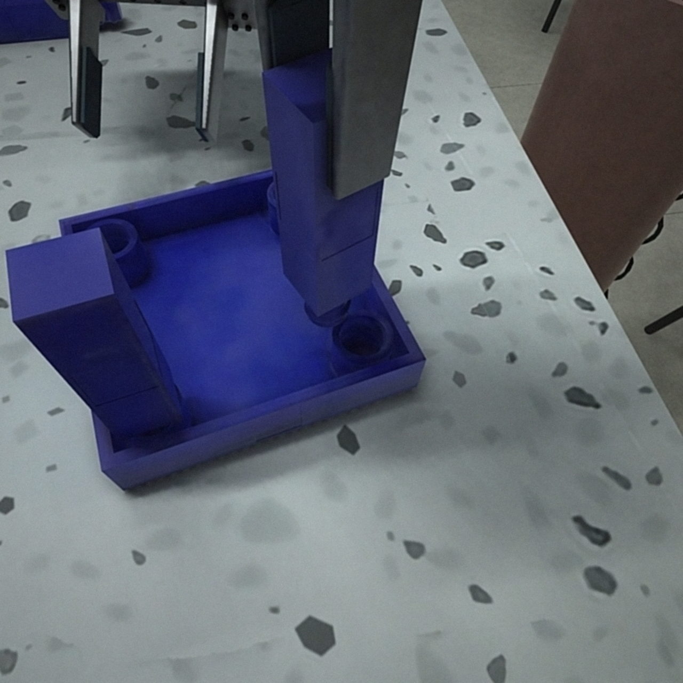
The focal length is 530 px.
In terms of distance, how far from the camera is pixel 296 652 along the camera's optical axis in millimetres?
230

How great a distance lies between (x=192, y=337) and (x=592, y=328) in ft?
0.790

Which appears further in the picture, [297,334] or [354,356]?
[297,334]

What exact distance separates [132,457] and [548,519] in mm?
203

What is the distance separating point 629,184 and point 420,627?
0.452 meters

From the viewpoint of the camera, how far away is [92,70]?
30.4 cm

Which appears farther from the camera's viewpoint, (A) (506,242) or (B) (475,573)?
(A) (506,242)

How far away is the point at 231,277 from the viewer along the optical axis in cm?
32.8

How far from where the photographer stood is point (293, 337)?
1.006 ft

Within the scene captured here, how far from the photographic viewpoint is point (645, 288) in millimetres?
1294

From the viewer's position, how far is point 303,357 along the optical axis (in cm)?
30.0

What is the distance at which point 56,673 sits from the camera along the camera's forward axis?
0.223m

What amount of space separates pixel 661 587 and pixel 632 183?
15.21 inches

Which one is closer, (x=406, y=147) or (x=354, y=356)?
(x=354, y=356)

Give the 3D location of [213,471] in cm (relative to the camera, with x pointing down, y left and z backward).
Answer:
(6.6, 6.5, -27.0)

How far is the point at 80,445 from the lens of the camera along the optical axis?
0.903 feet

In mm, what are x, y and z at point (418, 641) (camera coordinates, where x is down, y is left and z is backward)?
(133, -34, -234)
